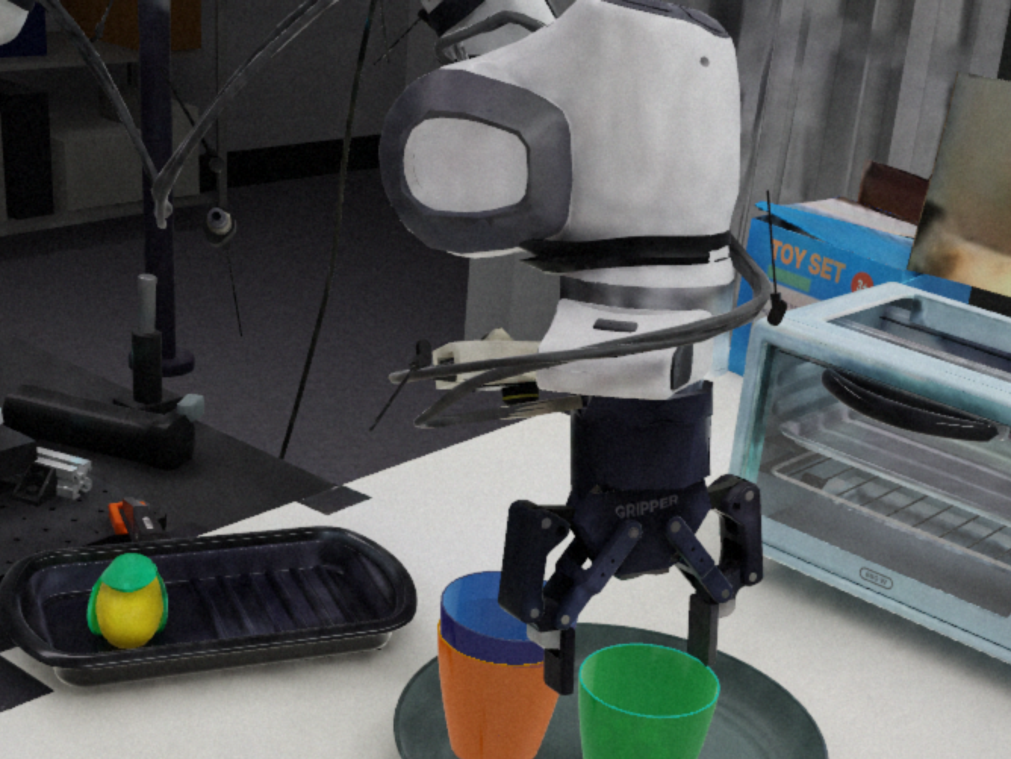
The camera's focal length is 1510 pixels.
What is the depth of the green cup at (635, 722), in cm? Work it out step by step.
Real span ≈ 7.1 cm
Opposite edges: (578, 704), (703, 743)
Span in the image = √((703 − 578)² + (743 − 704)²) = 131 px
Distance = focal length × real span / span in the image = 1510 × 7.1 / 131 = 81.8 cm
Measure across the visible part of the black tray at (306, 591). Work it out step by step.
Real span ≈ 25.4 cm
Opposite edges: (1, 624), (414, 587)
Span in the image = √((414 − 1)² + (624 − 587)²) = 415 px
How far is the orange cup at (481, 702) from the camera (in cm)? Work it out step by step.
Real span ≈ 6.5 cm
Opposite edges: (440, 686), (546, 729)
Span in the image = √((546 − 440)² + (729 − 686)²) = 114 px
Distance = focal length × real span / span in the image = 1510 × 6.5 / 114 = 86.1 cm
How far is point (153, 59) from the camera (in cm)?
136.4
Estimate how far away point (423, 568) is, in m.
1.094
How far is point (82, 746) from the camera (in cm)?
85.1
